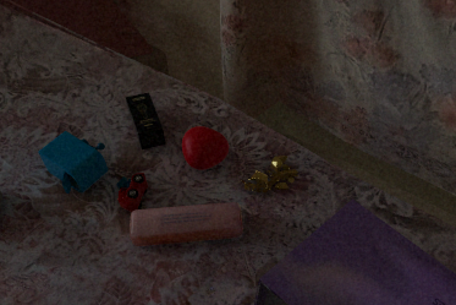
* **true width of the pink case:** 2 in
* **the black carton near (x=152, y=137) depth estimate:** 29 in
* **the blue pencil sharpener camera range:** 26 in
